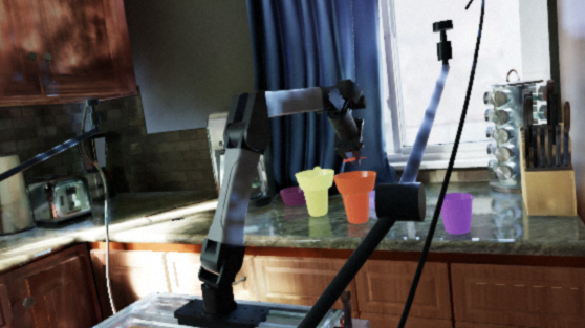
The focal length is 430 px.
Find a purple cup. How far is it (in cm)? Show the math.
Pixel: (457, 218)
Edge pixels: (441, 213), (471, 213)
Size in the image = 471 - 441 = 30 px
True size ≈ 6.7 cm
Distance = focal length · true size / size in the image = 430 · 6.7 / 30 = 96.0 cm
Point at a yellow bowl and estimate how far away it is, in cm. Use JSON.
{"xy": [321, 180], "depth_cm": 125.8}
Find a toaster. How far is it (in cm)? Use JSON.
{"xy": [71, 197], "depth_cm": 165.9}
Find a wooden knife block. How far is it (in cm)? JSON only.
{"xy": [547, 161], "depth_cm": 106.6}
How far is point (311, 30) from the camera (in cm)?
158.5
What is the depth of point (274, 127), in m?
1.767
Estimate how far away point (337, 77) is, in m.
1.566
